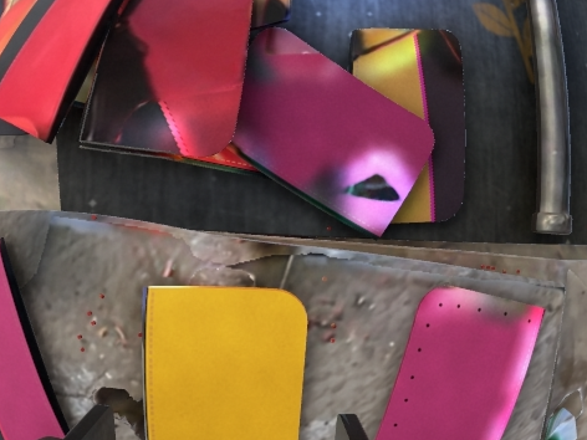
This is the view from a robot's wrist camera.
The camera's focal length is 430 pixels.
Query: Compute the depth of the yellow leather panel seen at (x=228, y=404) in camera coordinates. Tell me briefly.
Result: Looks like 0.18 meters.
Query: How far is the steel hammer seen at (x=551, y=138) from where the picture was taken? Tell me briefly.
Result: Estimated at 0.22 meters.
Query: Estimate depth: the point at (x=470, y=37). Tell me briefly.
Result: Approximately 0.24 meters.
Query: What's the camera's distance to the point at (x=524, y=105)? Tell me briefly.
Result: Looks like 0.24 meters.
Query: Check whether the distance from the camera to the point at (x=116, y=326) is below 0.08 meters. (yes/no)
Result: no
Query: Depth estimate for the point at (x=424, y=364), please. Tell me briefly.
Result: Its depth is about 0.19 meters.
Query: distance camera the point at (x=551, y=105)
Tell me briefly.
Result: The depth is 0.22 meters.
